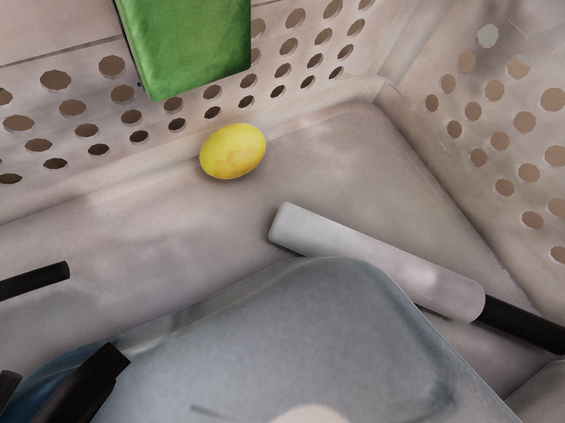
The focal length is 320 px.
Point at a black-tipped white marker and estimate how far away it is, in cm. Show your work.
Pixel: (555, 337)
Edge pixels: (415, 303), (432, 263)
Size in the image = √((432 − 415)² + (303 − 263)²) = 43 px
Actual size ≈ 1.5 cm
Depth = focal length × actual size / size in the image = 320 × 1.5 / 43 = 11.2 cm
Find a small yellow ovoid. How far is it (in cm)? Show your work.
Pixel: (243, 145)
Edge pixels: (201, 166), (263, 135)
Size in the image = √((263 − 201)² + (166 − 135)²) = 69 px
Actual size ≈ 2.4 cm
Depth = focal length × actual size / size in the image = 320 × 2.4 / 69 = 11.1 cm
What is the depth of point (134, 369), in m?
0.07
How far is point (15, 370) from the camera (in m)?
0.10
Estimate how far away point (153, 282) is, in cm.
10.9
